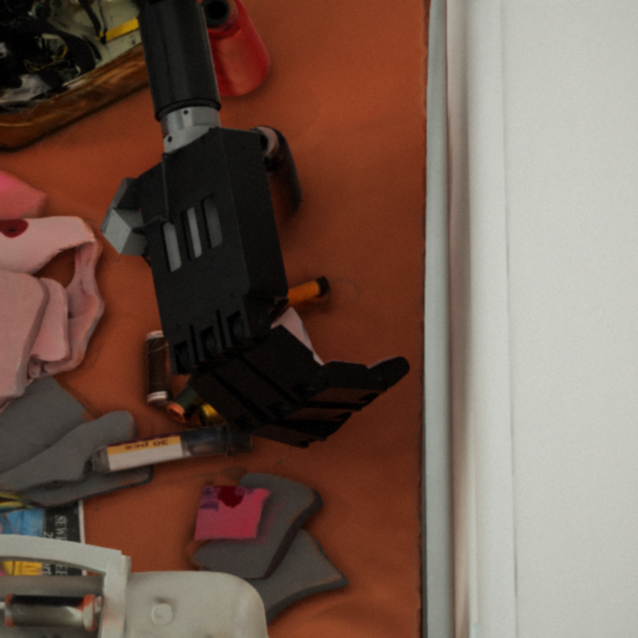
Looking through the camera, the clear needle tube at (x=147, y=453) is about 1.85 m away.
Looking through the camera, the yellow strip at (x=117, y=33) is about 2.02 m away.
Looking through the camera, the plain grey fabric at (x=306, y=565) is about 1.82 m away.
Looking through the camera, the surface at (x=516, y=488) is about 1.11 m away.
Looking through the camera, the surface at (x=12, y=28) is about 2.02 m away.
